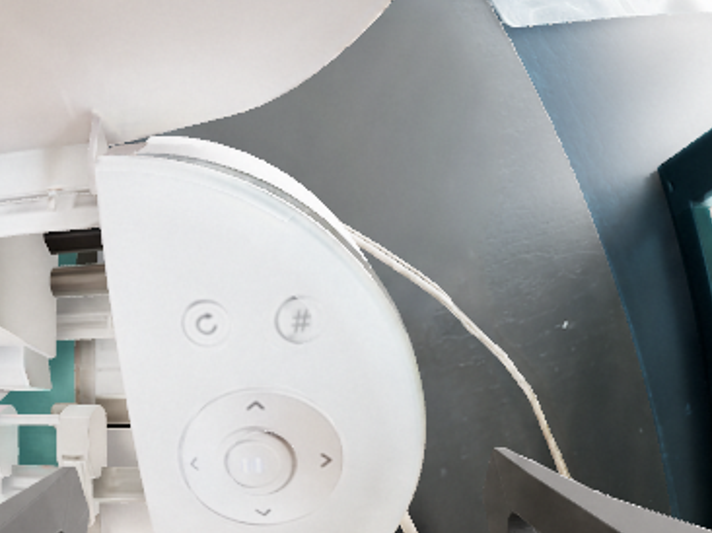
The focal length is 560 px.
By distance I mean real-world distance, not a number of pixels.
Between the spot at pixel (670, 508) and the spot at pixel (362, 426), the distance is 7.6 inches.
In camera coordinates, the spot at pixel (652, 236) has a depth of 10.0 inches.
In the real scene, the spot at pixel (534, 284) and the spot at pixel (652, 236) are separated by 3.0 inches, point to point.
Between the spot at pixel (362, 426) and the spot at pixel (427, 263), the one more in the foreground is the spot at pixel (362, 426).
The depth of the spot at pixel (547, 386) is 8.9 inches.
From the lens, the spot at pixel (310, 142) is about 9.4 inches away.
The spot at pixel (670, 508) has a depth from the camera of 8.7 inches.
